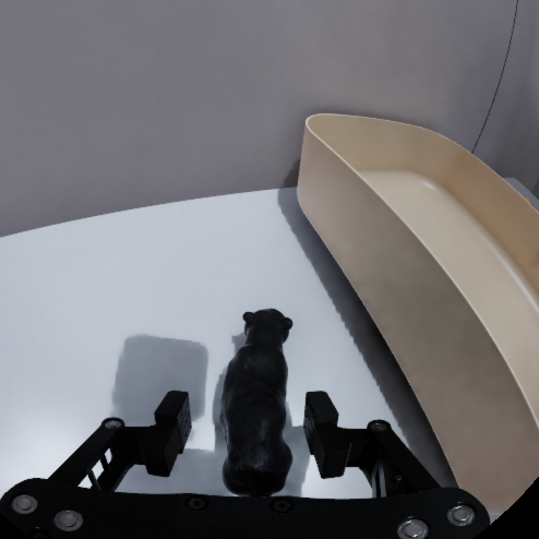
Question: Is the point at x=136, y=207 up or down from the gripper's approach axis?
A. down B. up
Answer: B

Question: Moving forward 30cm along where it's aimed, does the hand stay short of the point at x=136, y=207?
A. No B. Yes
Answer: A

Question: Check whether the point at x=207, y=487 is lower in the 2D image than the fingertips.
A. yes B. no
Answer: A

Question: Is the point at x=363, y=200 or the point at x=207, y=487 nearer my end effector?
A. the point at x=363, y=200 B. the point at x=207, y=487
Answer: B

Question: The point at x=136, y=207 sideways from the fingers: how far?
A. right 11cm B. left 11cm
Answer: B

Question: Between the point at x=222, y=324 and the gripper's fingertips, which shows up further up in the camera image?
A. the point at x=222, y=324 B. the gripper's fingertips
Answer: A

